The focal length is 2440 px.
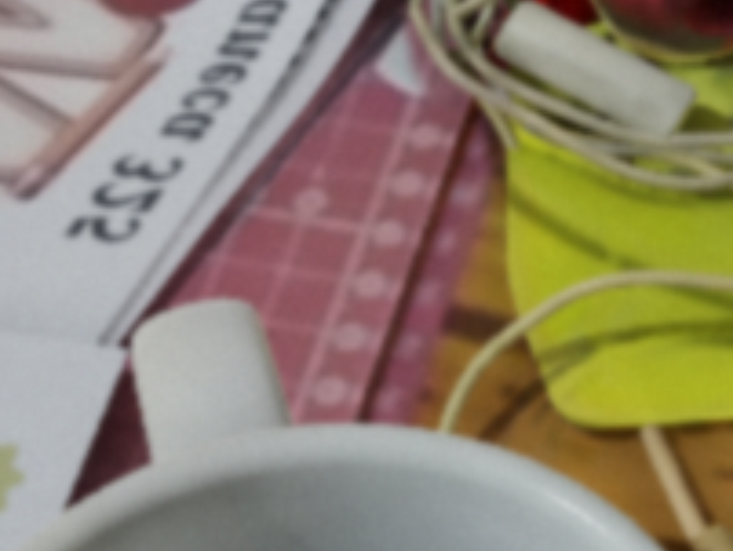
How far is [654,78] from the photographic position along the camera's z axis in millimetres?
381

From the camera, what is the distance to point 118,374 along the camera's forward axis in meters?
0.361

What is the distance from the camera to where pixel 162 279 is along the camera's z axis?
380 millimetres

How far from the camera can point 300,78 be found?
15.93 inches

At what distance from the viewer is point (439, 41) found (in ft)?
1.294

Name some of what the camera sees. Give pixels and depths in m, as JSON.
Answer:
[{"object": "off-white cord", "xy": [523, 38], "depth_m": 0.386}]

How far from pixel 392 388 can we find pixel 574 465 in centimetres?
3.1

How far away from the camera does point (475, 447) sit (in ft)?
0.795

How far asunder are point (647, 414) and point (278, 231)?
0.068 meters

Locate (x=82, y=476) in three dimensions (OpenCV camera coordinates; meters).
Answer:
(-0.041, 0.029, 0.363)

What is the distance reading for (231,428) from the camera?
0.841 feet

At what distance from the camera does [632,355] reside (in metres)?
0.364

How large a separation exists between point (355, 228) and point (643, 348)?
52 mm

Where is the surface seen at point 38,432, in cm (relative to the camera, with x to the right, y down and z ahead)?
(-4.7, 2.3, 35.6)
